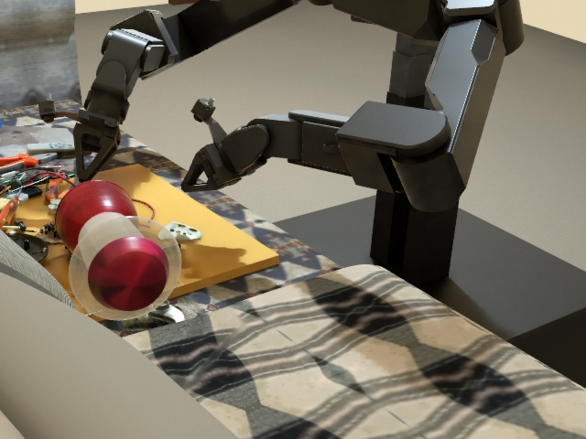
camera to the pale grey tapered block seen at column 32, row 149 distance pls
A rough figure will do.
208cm
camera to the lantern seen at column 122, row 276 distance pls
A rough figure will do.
149cm
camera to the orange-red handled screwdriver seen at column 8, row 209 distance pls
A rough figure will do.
179cm
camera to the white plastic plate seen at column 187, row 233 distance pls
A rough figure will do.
178cm
